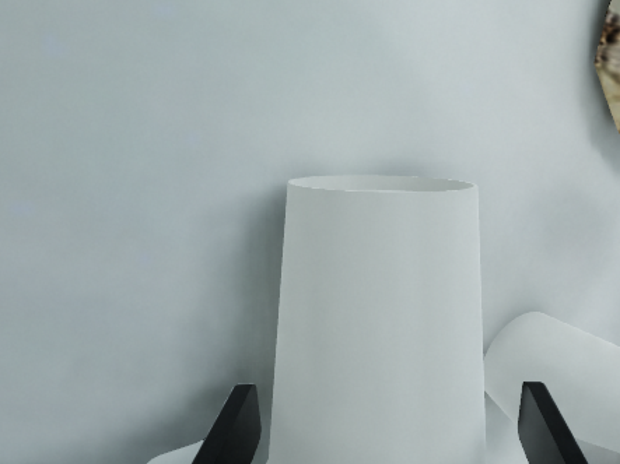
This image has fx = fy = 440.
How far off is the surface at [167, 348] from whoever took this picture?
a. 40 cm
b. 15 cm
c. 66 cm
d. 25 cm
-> b
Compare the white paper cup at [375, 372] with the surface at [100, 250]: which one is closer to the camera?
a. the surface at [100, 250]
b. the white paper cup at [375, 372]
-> b
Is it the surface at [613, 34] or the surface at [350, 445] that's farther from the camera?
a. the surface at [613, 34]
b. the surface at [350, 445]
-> a
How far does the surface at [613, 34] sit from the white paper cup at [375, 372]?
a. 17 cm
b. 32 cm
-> a
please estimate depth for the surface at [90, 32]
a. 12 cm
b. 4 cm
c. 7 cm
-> a
